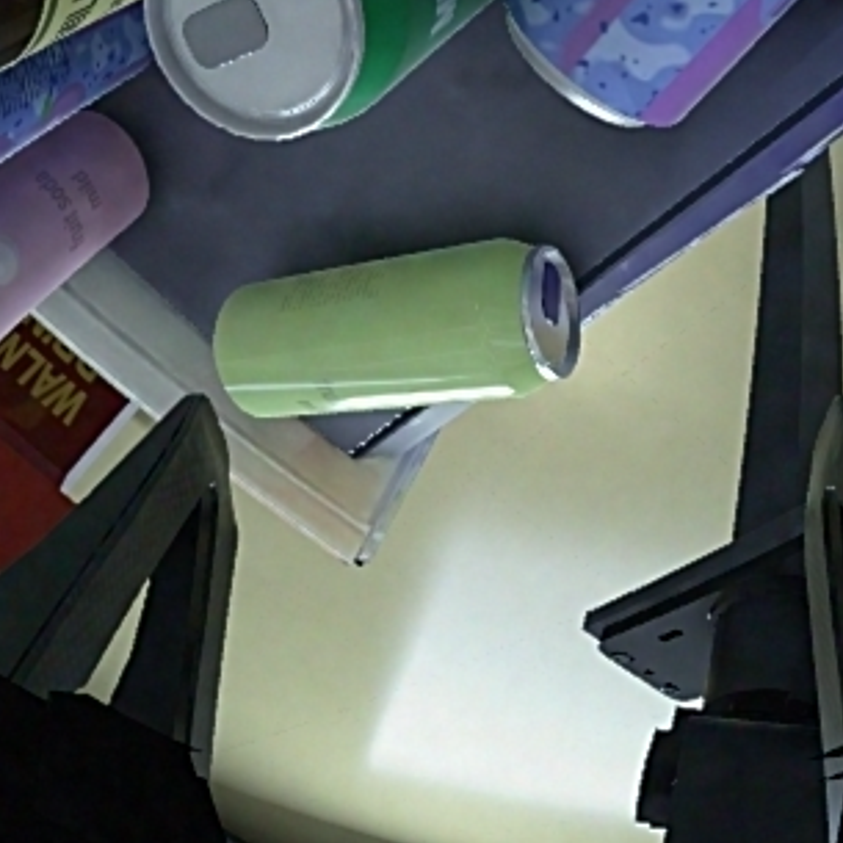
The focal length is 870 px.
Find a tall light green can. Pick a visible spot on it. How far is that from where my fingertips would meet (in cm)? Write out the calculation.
Where the fingertips would meet: at (516, 437), depth: about 11.5 cm
Tall light green can: at (487, 346), depth: about 28.9 cm
Forward = object depth - fingertip depth = 28.9 - 11.5 = 17.4 cm
Right of the fingertips: about -0.9 cm
Down from the fingertips: about -0.2 cm
Straight-line distance = sqrt(forward^2 + right^2 + down^2) = sqrt(17.4^2 + (-0.9)^2 + (-0.2)^2) = 17.4 cm
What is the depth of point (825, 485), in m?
0.109
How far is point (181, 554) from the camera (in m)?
0.107
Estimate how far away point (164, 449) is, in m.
0.099
